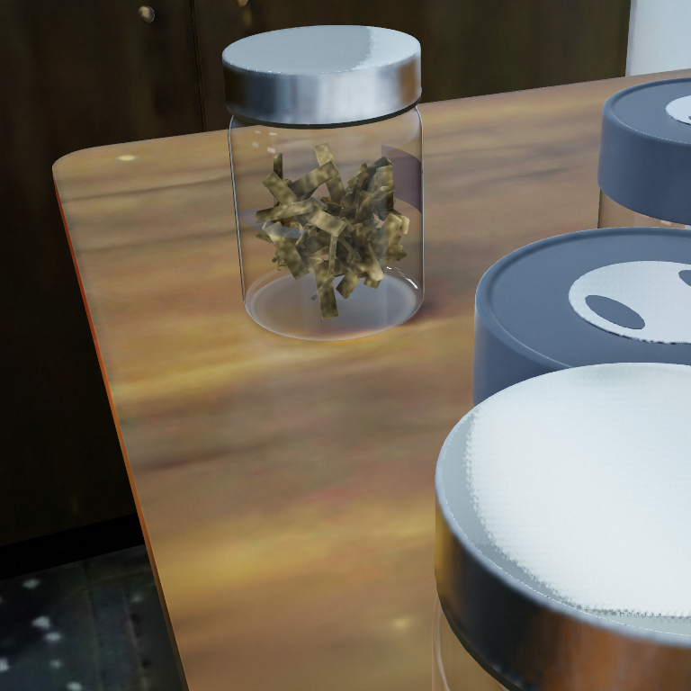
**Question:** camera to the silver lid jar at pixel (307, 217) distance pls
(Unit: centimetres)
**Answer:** 45.9 centimeters.

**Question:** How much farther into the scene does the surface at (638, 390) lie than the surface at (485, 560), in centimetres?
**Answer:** 4.1 centimeters.

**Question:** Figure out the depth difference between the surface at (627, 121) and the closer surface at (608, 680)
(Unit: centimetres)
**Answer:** 23.7 centimeters.

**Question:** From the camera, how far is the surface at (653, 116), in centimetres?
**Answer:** 40.9 centimeters.

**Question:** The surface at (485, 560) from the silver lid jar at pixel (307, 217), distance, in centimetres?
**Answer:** 29.7 centimeters.

